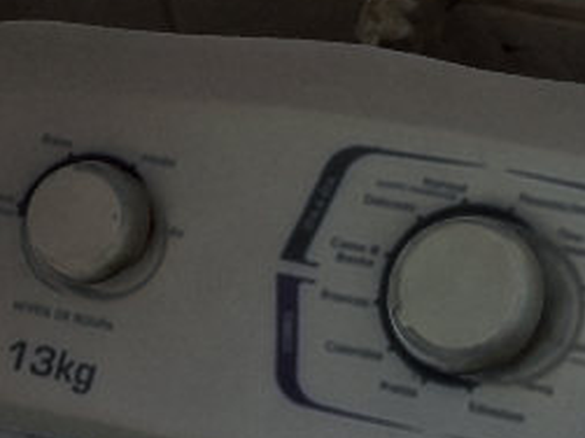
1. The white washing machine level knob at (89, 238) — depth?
96.6cm
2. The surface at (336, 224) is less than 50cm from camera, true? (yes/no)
No
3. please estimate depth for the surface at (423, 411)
92.8cm
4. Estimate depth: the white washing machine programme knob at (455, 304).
91.4cm
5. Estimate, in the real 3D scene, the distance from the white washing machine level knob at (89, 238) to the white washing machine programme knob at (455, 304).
14.9cm
